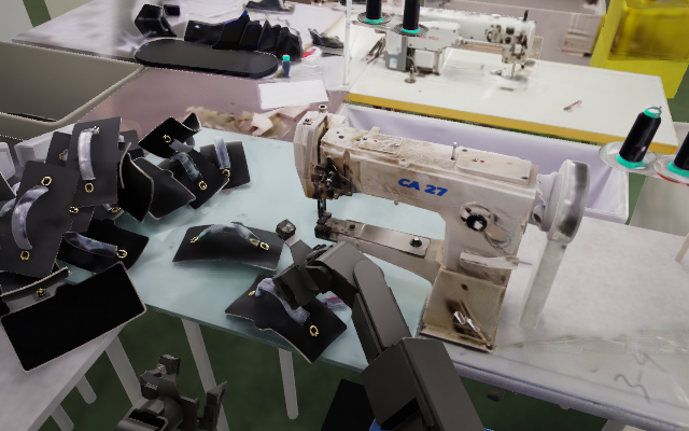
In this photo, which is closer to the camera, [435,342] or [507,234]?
[435,342]

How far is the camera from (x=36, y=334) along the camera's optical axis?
1.025 metres

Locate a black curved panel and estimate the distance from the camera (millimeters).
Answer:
(163, 138), 1364 millimeters

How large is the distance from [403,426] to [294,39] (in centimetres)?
181.0

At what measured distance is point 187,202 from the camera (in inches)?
52.37

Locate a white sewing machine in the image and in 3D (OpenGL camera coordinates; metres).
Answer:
(474, 240), at (0.236, -0.046, -0.943)

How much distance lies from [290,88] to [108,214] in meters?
0.850

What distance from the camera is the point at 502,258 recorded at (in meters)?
0.933

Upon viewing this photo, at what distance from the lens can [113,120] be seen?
4.364ft

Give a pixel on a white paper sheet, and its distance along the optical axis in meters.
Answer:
[280,96], 1.867 meters

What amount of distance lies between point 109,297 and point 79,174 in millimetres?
315

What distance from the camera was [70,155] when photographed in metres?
1.274

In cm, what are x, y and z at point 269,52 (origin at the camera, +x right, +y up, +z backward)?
(-30.5, 66.5, -211.4)

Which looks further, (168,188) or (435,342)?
(168,188)

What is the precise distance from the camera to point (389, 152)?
91.4 cm

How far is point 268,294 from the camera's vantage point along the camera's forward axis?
1088mm

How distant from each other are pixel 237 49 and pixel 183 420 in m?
1.638

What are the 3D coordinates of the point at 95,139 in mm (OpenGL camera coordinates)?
(-623, 190, -1295)

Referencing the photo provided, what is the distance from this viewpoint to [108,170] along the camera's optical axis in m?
1.254

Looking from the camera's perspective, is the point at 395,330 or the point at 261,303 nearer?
the point at 395,330
